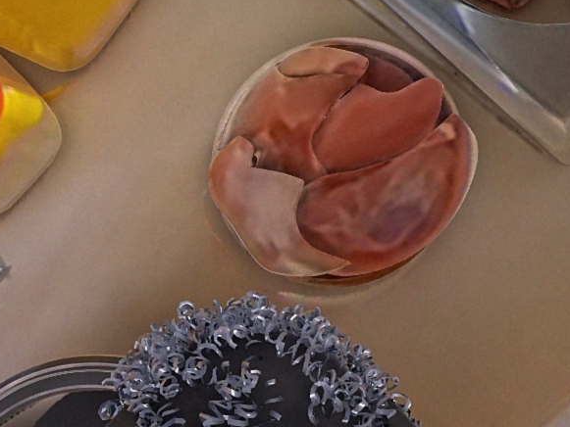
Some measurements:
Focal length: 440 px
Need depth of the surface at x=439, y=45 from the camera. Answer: about 0.271 meters
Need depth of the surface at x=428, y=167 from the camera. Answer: about 0.240 meters
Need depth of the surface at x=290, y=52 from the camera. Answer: about 0.272 meters
